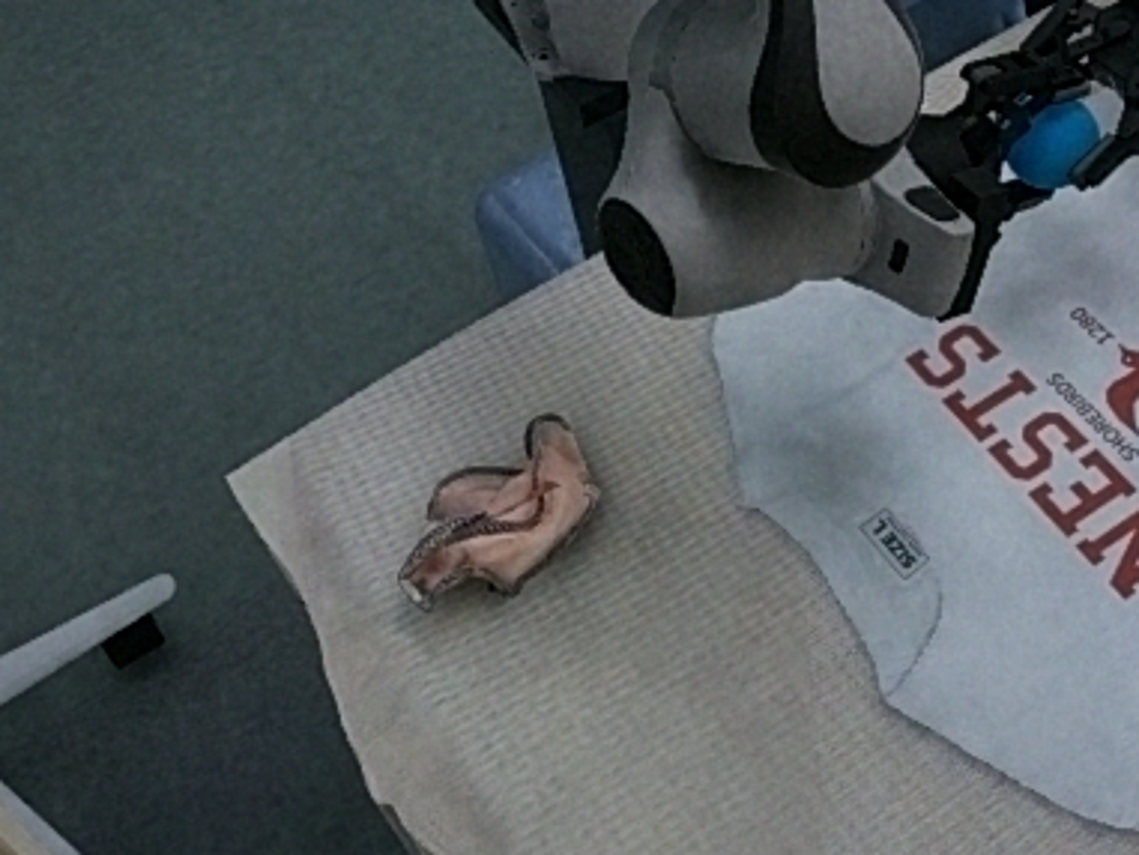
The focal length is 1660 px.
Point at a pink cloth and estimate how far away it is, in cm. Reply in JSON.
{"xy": [527, 515], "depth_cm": 105.2}
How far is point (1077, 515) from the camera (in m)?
1.075
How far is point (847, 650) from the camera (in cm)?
103.1
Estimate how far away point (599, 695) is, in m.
1.026
